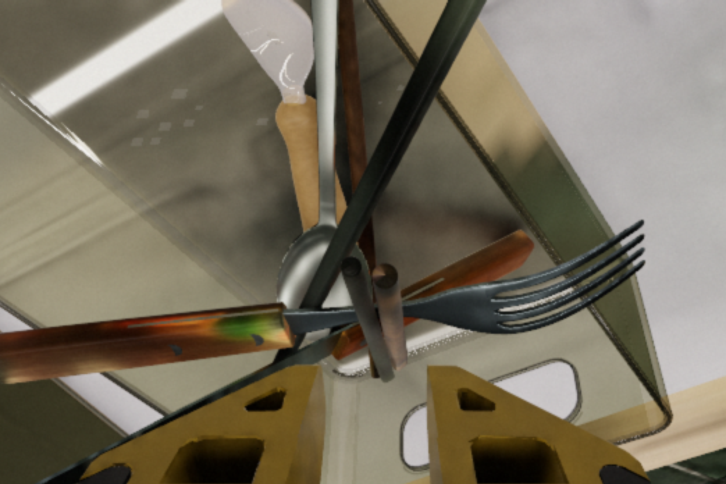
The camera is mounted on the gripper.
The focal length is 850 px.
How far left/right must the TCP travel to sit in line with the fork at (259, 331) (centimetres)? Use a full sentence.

The lateral offset of the fork at (259, 331) from the gripper fingertips is 3.8cm left.

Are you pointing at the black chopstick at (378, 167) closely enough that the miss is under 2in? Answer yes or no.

yes

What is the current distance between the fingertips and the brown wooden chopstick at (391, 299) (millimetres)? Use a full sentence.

The gap from the gripper tips to the brown wooden chopstick at (391, 299) is around 32mm.

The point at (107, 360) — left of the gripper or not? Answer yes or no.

yes

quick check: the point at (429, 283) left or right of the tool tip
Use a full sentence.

Horizontally, the point at (429, 283) is offset from the gripper to the right.

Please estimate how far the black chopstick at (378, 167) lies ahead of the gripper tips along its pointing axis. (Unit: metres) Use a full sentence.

Depth-wise, along the approach, the black chopstick at (378, 167) lies in front of the fingers by 0.081m.

